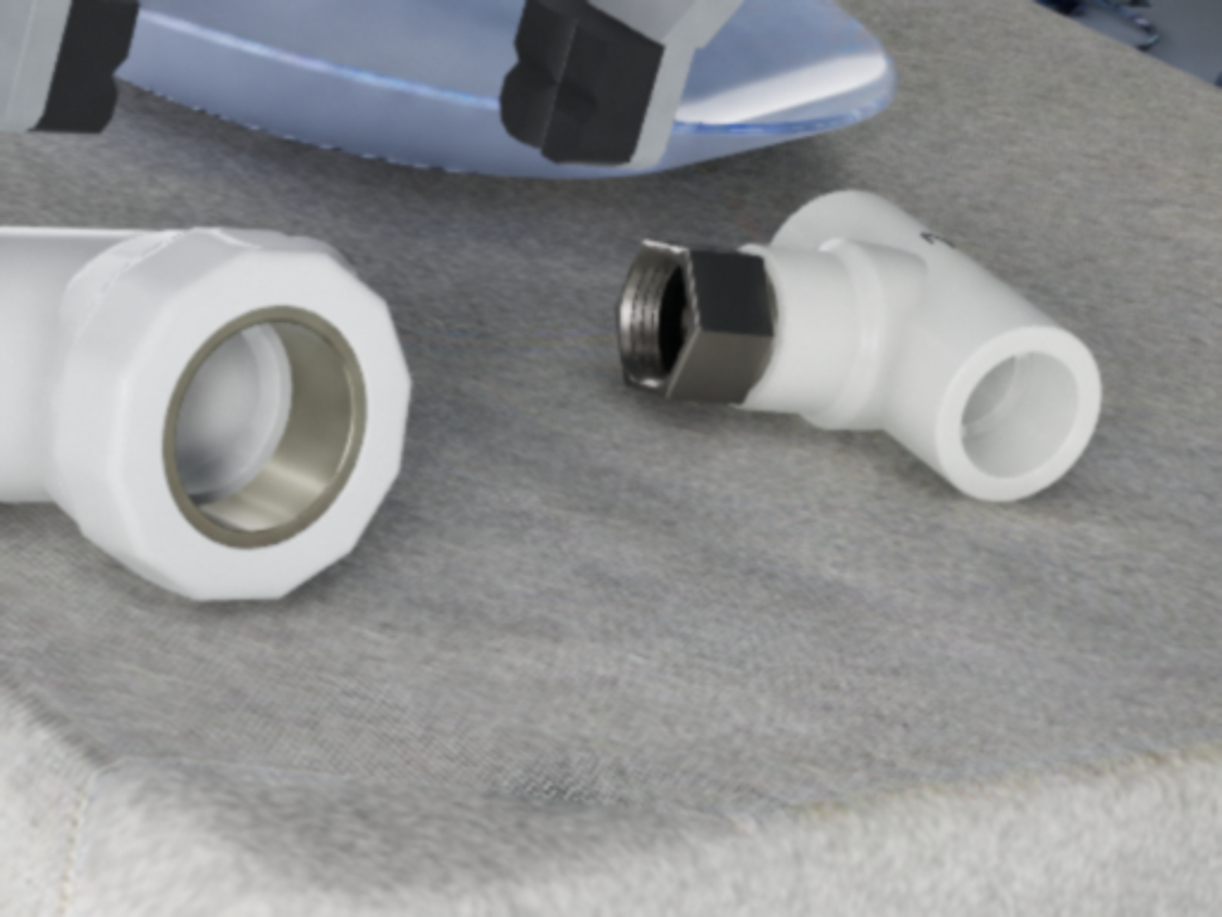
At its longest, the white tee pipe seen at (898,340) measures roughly 2.9 inches.
